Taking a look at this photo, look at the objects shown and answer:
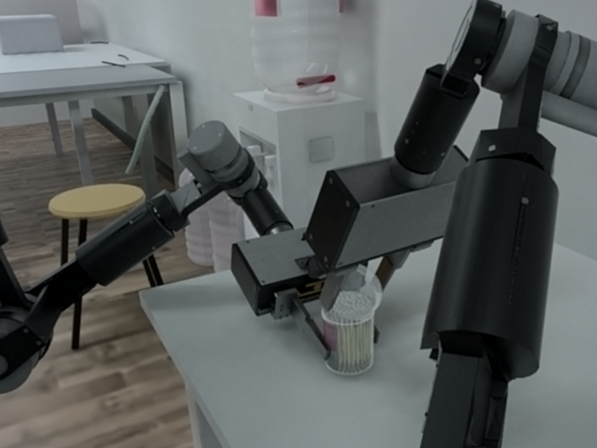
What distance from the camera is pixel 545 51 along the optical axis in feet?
1.304

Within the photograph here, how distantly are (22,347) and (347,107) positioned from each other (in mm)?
1230

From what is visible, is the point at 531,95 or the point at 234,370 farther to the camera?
the point at 234,370

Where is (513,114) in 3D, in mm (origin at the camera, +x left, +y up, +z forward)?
(-137, 70, 389)

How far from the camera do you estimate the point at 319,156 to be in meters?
1.769

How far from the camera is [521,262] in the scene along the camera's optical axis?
0.313 meters

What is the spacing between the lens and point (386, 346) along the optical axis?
0.707 meters

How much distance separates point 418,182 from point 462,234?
17.5 centimetres

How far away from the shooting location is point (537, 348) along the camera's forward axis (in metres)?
0.301

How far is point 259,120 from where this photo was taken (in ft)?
5.853

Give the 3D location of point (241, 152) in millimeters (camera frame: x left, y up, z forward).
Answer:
(72, 92, 812)

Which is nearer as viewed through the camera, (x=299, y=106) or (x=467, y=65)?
(x=467, y=65)

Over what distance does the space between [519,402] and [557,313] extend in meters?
0.199

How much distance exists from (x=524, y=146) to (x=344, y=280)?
10.27 inches

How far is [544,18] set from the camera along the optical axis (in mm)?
408

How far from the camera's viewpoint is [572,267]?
87.1 centimetres

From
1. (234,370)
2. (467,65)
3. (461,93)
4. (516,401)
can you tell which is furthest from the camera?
(234,370)
